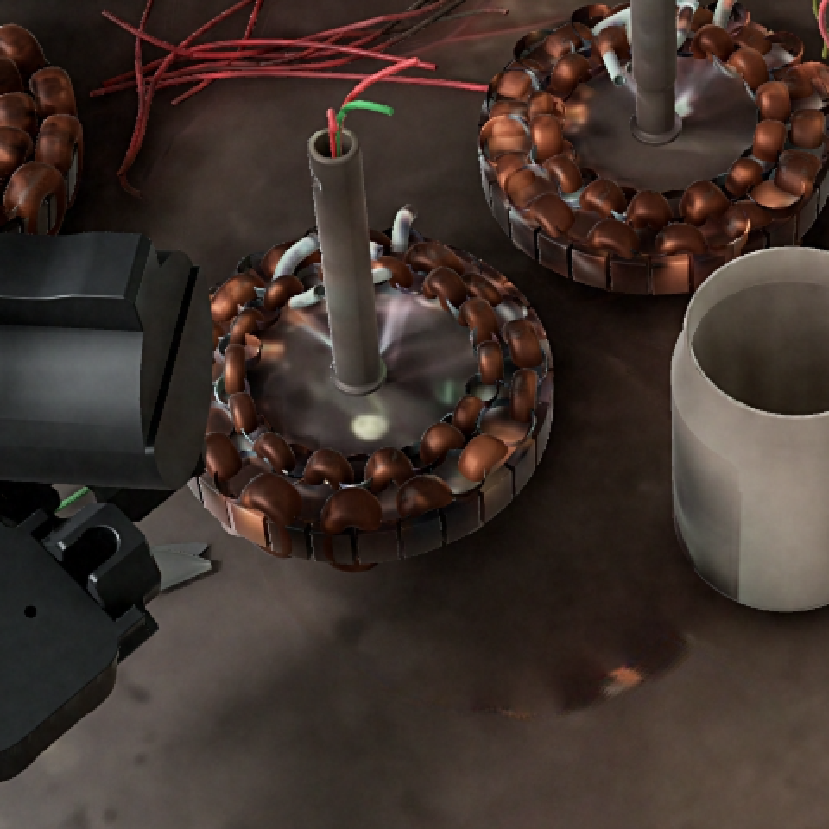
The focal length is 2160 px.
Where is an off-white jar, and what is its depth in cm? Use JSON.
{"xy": [753, 475], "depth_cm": 67.1}
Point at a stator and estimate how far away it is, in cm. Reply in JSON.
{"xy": [615, 156], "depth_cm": 81.7}
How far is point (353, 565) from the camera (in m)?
0.73
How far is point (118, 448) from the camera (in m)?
0.49
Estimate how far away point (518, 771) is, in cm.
70.9
